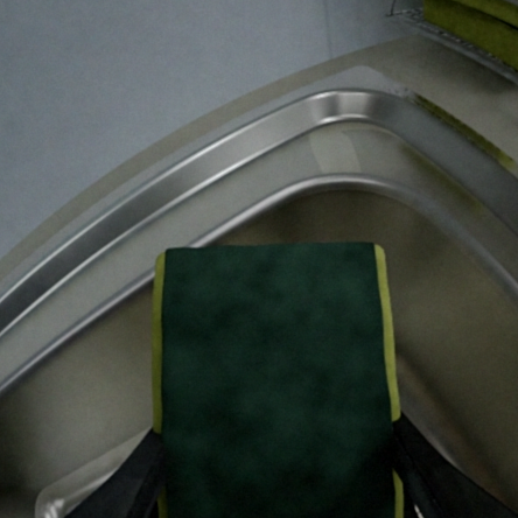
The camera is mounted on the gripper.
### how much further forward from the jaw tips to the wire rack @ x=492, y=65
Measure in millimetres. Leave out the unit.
129

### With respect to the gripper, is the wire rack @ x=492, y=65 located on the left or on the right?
right

